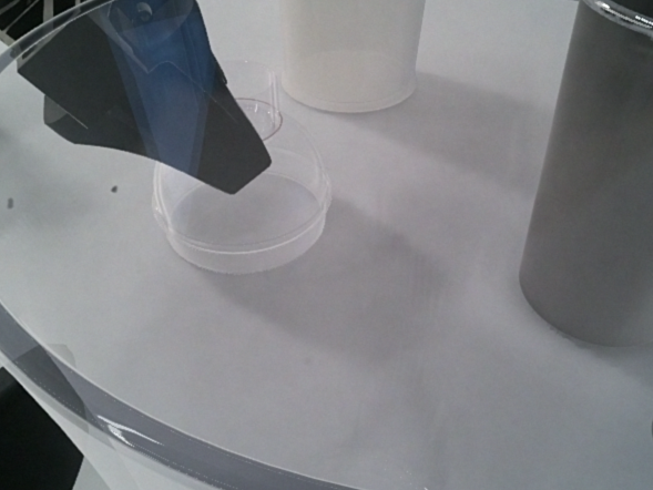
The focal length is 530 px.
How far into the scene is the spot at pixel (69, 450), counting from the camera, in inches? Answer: roughly 3.4 in
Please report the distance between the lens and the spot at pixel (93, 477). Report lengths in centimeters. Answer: roughly 17.5 cm
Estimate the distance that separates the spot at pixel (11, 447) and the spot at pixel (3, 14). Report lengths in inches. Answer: roughly 5.2 in
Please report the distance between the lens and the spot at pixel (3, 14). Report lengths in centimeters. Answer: roughly 15.0 cm
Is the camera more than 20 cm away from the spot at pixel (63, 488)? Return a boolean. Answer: false
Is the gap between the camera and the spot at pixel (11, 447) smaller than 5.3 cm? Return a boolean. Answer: false
